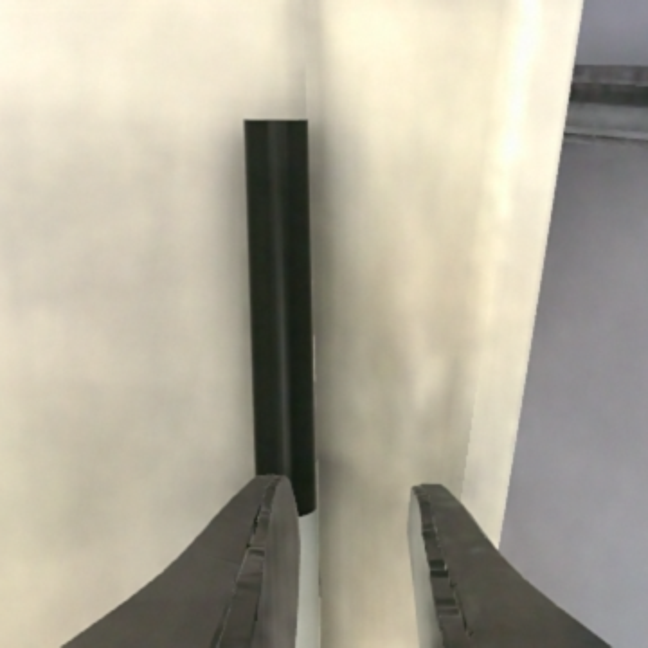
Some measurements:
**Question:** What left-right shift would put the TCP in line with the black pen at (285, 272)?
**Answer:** About 0.9 cm left, I think.

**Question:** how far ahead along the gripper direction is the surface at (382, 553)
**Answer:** Still 0.8 cm.

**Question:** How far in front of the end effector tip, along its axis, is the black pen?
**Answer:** 3.3 cm ahead.

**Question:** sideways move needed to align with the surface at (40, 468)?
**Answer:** Something like 4.0 cm left.

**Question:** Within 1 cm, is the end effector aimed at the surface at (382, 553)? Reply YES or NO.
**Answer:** NO

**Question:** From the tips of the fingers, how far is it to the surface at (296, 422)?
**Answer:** About 2.6 cm from the surface at (296, 422).

